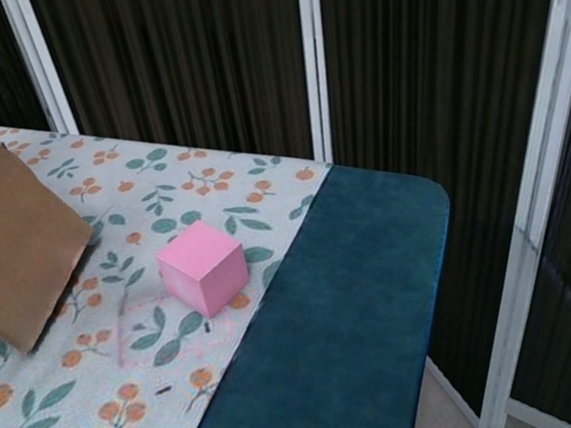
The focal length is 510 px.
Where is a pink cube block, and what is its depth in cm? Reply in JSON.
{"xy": [208, 276], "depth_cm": 53.1}
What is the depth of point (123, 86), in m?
1.363
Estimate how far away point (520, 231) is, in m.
0.776
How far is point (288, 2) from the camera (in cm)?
120.1
